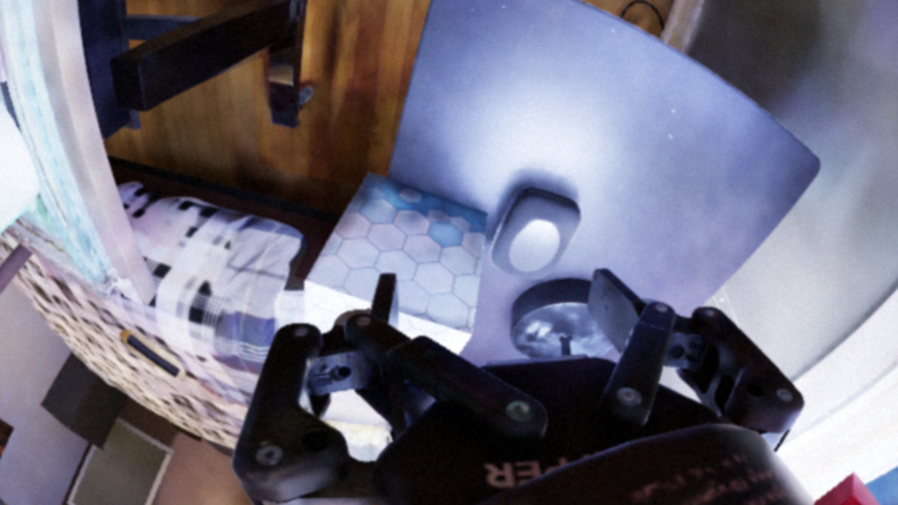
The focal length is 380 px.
Q: In the picture from the camera on the wrist, what's the up/down difference between pixel (664,54) and the gripper's direction line? Round it. Reply in plain English.
A: You need 13 centimeters up.
Q: Is pixel (510,160) positioned to the left or right of the gripper in this frame? Reply in plain English.
A: right
Q: How far must the end effector travel sideways and vertically to aim directly at pixel (637,109)? Round it. Reply in plain English.
A: That's 12 centimeters right and 9 centimeters up.
Q: What is the forward (approach-axis) distance from the jaw tips to pixel (510,160)? Round it. Reply in plain English.
A: Around 13 centimeters forward.
Q: Pixel (664,54) on the left side of the tool?
A: nope
Q: How far forward is pixel (664,54), measured from the fingertips along where the gripper points? Round it. Reply in plain English.
A: About 7 centimeters along the axis.
Q: How far off is pixel (637,109) from whoever took this picture? Round it. Reply in plain English.
A: Close to 23 centimeters.
Q: Determine the vertical component, in the gripper camera image, of pixel (510,160)'s offset from the gripper's pointing line. Round it. Reply in plain English.
A: I'd say 4 centimeters up.
